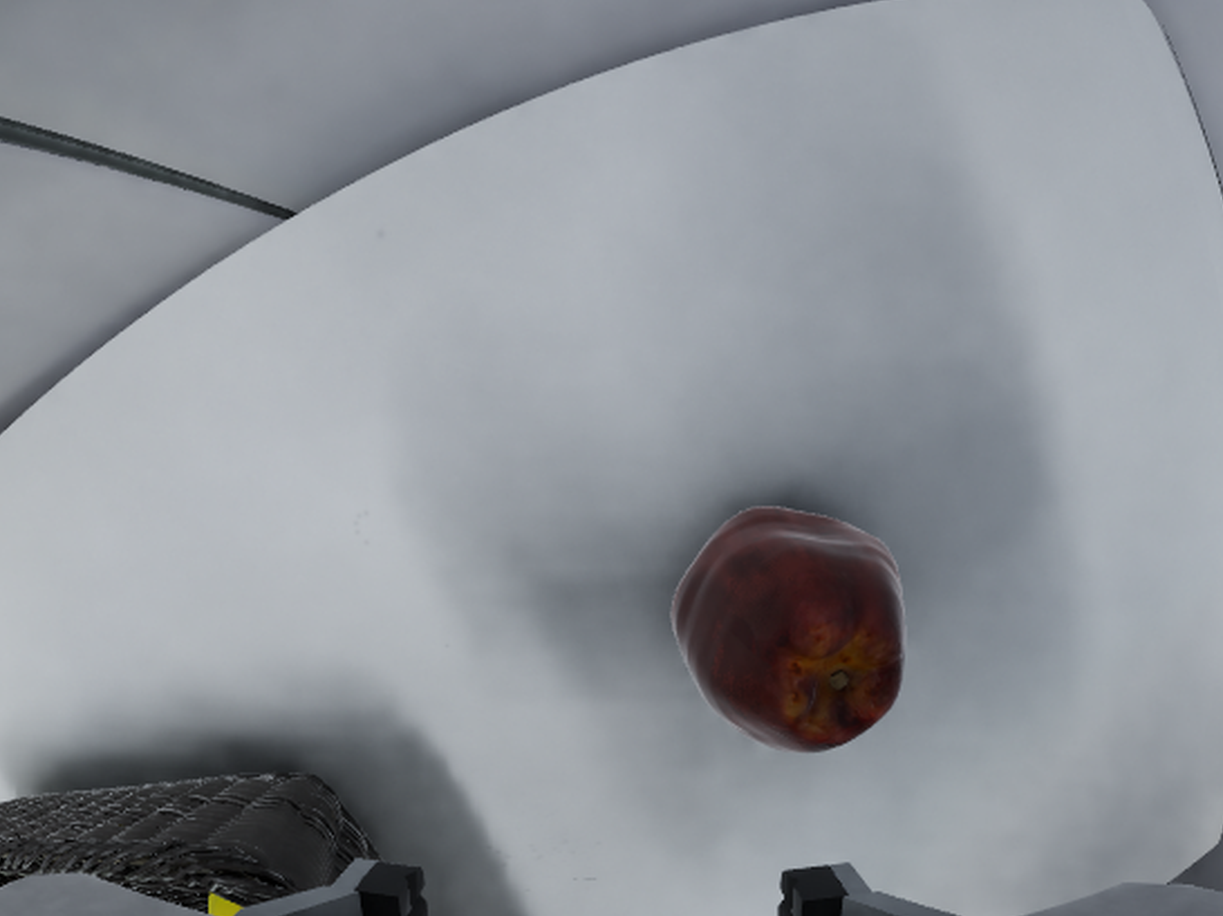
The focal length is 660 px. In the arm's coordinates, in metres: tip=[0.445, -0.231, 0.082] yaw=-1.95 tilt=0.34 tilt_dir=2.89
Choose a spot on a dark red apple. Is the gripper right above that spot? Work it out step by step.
Dark red apple: at (809, 587)
Going straight down, the gripper lands at: (594, 649)
Error right in the picture ~ 0.054 m
Error up in the picture ~ 0.054 m
Picture right, in the arm's axes = (cos(yaw), sin(yaw)) = (cos(-1.95), sin(-1.95)) = (-0.370, -0.929)
Picture up, in the arm's axes = (-sin(yaw), cos(yaw)) = (0.929, -0.370)
Move = error right * picture right + error up * picture up = 0.054 * (-0.370, -0.929) + 0.054 * (0.929, -0.370) = (0.030, -0.070) m
Goal = tip + move = (0.445, -0.231) + (0.030, -0.070) = (0.475, -0.301) m
Length of the move = sqrt(0.030**2 + (-0.070)**2) = 0.076 m
Lined up (within 0.02 m)? 0.076 >= 0.02, so no
